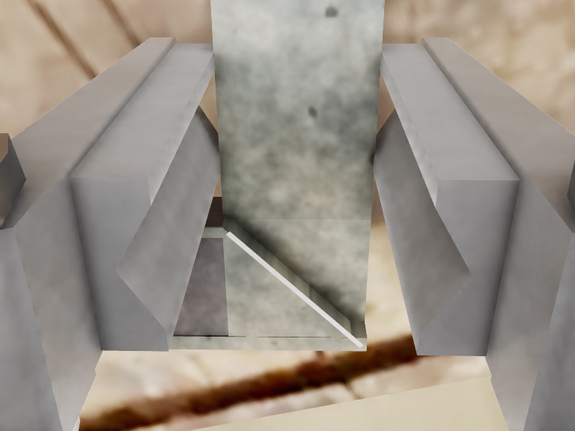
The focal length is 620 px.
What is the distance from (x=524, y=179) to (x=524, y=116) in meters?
0.02

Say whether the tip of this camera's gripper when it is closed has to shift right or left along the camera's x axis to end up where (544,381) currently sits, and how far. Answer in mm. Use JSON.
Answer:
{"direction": "right", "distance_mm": 20}

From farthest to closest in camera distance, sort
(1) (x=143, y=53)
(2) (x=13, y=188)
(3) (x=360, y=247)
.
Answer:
(3) (x=360, y=247)
(1) (x=143, y=53)
(2) (x=13, y=188)

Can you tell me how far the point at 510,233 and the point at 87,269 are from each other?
4.2 centimetres

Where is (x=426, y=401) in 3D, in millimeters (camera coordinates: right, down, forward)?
(29, 39, 130)

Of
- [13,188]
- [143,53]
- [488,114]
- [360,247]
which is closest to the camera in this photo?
[13,188]

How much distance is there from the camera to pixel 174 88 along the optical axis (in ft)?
0.27

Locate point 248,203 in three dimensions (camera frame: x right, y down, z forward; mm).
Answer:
(-7, -2, 114)

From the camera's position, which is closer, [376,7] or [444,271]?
[444,271]

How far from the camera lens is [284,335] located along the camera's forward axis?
4.75 inches

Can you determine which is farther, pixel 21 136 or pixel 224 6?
pixel 224 6

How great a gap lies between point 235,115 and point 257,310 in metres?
0.04

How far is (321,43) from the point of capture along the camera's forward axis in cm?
10.1

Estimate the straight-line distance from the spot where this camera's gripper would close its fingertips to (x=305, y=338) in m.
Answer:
0.04

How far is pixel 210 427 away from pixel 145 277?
0.09 m

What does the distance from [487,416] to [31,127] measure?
0.10 meters

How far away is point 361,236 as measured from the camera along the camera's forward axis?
0.12 metres

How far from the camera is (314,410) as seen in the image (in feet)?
0.45

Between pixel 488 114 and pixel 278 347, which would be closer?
pixel 488 114

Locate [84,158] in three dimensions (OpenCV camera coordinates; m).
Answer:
(-0.021, -0.006, 0.062)

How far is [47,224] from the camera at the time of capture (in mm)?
54

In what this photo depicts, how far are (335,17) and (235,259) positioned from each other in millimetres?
45

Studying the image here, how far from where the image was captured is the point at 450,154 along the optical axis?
0.06 m

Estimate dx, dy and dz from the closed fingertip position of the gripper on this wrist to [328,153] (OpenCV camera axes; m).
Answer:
(0.005, 0.009, -0.001)

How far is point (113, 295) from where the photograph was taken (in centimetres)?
6.5

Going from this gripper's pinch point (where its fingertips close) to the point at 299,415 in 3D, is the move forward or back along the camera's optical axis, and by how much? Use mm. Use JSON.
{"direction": "forward", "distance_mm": 27}

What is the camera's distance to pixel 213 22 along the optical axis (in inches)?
3.92
